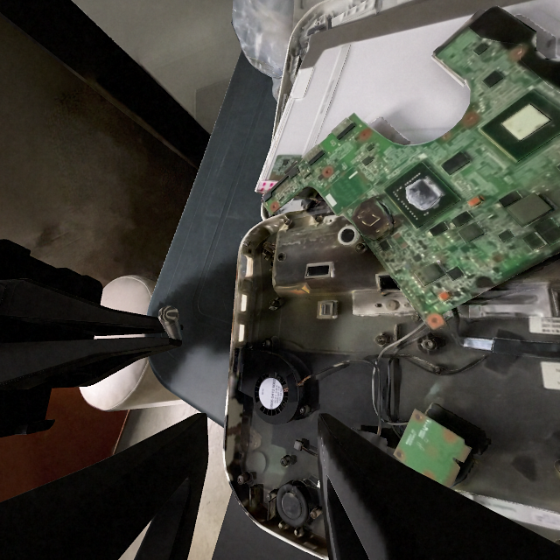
3D distance between the small green wifi card @ 430,443 and the green motherboard @ 451,211: 12.3 cm
camera proximity the small silver screwdriver @ 172,325 vs the green motherboard @ 451,211: the small silver screwdriver
the black cooling fan @ 285,396 depth estimate: 19.3 cm
pixel 365,80 camera distance: 20.5 cm
